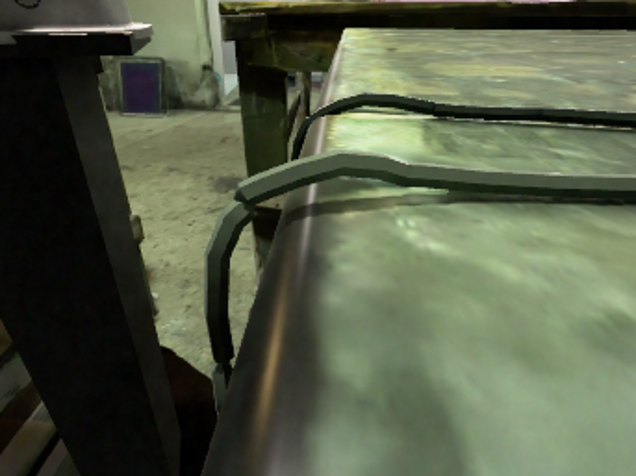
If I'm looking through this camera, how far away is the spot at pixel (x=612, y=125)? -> 14.0 centimeters.
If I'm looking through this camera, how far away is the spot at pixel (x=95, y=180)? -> 41.5 centimeters.
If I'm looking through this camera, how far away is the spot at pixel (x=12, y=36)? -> 29.5 centimeters.
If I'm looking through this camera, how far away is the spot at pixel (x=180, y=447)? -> 83.3 centimeters.
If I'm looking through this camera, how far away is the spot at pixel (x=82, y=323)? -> 47.6 centimeters.
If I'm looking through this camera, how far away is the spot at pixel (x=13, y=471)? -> 76.4 centimeters.
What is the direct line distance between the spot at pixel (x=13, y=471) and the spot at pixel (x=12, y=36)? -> 89.1 centimeters.
